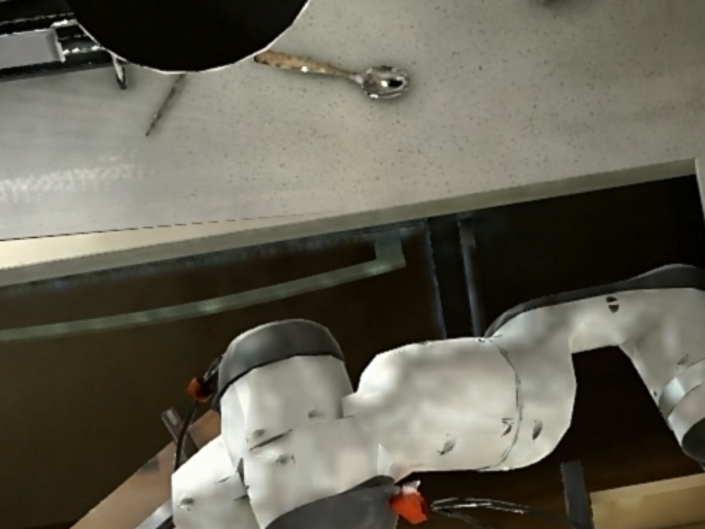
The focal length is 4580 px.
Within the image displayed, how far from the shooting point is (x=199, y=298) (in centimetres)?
457.2

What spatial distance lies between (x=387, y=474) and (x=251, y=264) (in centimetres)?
81.7

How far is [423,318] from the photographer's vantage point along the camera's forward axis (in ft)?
15.45

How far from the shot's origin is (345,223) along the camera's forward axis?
443.8cm

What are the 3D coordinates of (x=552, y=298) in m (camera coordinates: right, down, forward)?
(0.169, 0.029, 3.867)

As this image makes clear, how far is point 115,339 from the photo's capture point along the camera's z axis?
464.6 cm

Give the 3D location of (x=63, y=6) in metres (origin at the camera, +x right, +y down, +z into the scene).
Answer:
(-0.282, -0.252, 4.468)

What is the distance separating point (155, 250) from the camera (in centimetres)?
443.5

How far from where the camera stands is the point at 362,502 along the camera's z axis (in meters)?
3.70

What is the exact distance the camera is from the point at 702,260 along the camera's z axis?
4687mm

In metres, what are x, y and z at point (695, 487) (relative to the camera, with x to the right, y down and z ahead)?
(0.327, 0.212, 4.358)

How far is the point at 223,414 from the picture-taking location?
3783 mm

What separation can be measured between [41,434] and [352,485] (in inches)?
48.02

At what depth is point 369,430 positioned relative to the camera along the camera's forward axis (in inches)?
146.31
